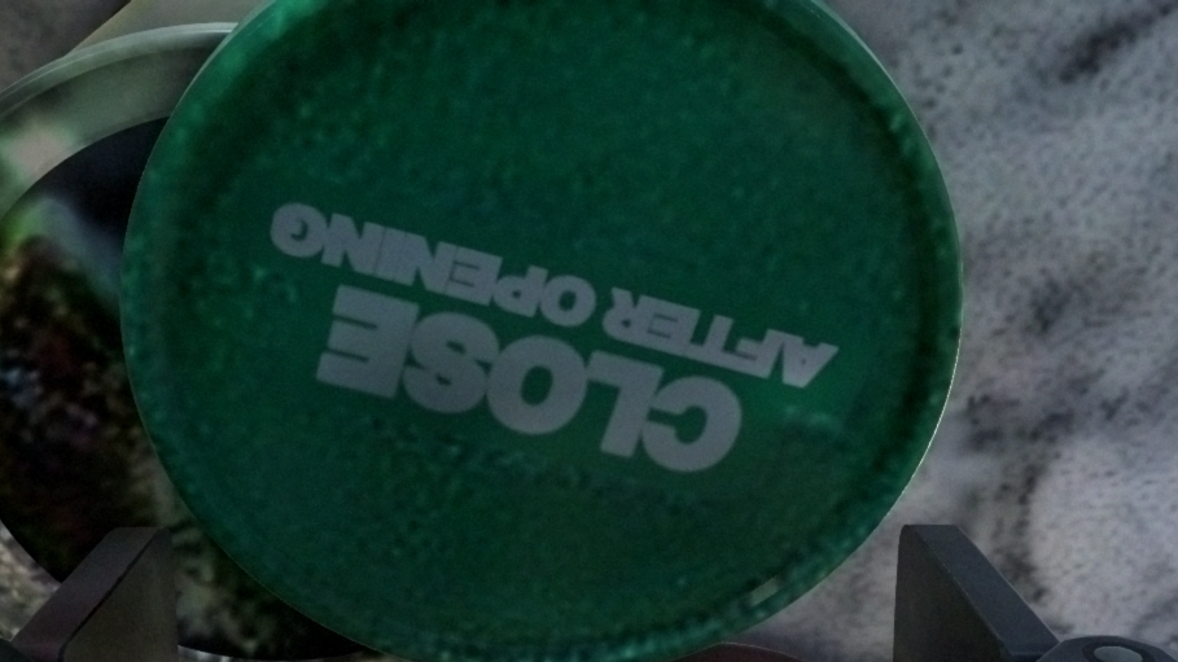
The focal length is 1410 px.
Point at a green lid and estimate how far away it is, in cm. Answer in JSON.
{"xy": [554, 223], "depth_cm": 13.9}
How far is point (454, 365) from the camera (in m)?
0.15
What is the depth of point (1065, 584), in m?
0.24
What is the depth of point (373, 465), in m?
0.15
